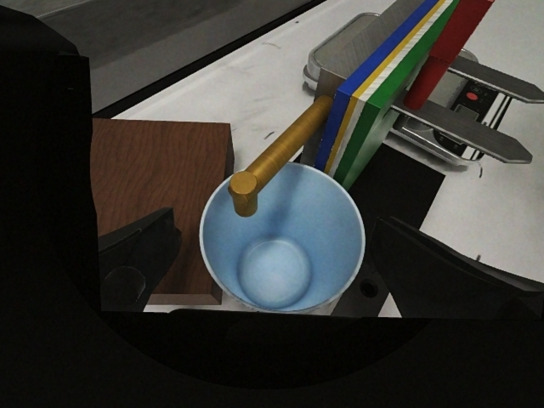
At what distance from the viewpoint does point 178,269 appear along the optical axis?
0.465ft

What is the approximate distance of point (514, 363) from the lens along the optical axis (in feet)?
0.047

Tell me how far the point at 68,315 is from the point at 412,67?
5.13 inches

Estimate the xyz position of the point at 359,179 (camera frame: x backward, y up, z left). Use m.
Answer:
(-0.225, 0.022, -0.079)

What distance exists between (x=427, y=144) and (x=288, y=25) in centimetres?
26.6

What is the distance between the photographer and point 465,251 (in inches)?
7.96

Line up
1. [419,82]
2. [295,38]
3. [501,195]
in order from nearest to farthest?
1. [419,82]
2. [501,195]
3. [295,38]

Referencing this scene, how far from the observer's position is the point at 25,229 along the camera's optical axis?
1.3cm

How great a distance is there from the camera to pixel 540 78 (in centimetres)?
32.3

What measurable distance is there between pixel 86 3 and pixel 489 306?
0.284 metres

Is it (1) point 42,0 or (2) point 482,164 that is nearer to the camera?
(1) point 42,0

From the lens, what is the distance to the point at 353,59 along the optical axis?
0.110m

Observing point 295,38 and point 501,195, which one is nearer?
point 501,195

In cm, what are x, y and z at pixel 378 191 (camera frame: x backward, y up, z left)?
(-21.9, 1.1, -9.3)

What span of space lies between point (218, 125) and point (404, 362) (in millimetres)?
202

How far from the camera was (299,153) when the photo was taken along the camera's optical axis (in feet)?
0.804

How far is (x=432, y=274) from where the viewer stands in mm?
82
